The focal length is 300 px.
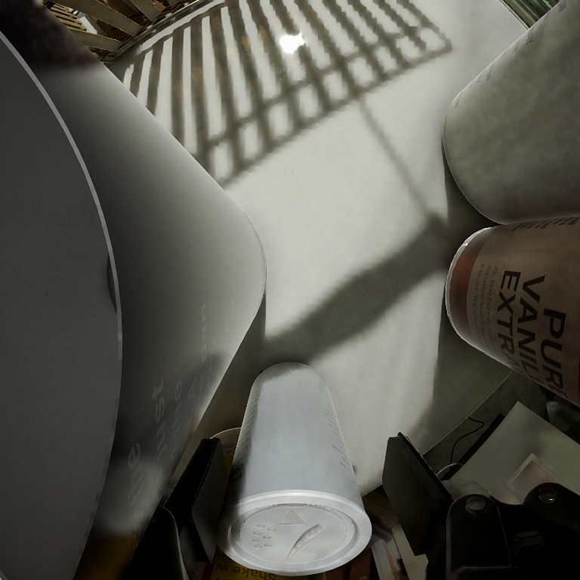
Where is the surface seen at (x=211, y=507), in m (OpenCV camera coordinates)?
(-0.021, 0.059, 0.065)

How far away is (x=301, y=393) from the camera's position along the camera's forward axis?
0.361 feet

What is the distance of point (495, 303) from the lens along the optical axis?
95 mm

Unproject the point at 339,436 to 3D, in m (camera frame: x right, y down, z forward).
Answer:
(0.017, 0.049, 0.093)

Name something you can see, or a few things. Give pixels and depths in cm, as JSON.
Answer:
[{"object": "white cylindrical container", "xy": [302, 507], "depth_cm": 5.9}]

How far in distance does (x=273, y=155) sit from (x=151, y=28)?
118 millimetres

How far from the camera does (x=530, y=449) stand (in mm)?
733

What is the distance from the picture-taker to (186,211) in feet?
0.10

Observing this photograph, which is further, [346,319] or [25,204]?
[346,319]

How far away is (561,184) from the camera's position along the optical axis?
0.235 ft

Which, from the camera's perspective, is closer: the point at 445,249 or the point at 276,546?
the point at 276,546

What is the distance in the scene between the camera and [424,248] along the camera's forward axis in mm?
138

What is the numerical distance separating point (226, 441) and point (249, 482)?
7.6cm

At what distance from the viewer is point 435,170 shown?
134 millimetres

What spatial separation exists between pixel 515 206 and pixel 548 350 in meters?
0.07

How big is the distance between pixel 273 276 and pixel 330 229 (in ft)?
0.11

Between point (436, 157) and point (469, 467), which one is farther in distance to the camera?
point (469, 467)

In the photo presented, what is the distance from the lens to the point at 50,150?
60 millimetres
